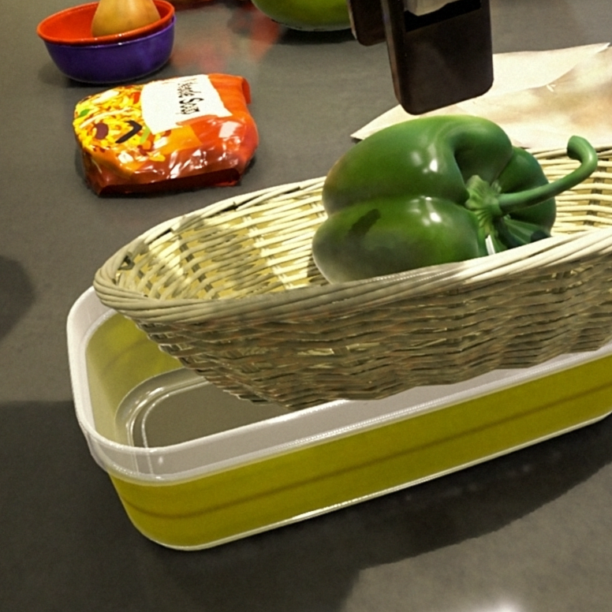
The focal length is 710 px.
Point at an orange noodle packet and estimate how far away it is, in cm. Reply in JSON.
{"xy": [201, 108], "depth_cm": 53.6}
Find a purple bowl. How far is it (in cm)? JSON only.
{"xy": [96, 59], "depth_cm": 68.1}
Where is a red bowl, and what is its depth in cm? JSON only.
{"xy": [67, 27], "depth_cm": 76.5}
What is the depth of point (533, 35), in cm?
70.2
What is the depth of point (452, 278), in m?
0.179
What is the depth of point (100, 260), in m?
0.450
